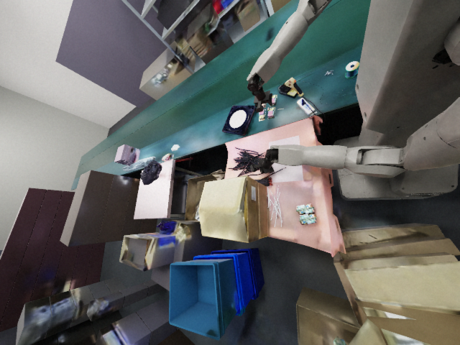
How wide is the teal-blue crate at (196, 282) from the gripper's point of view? 547mm, roughly.
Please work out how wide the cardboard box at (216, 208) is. The cardboard box at (216, 208): about 340mm.
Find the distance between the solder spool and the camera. I'd estimate 795mm.
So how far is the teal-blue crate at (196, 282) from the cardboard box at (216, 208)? Just about 1043mm.
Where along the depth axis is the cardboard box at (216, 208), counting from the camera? The depth is 783mm.
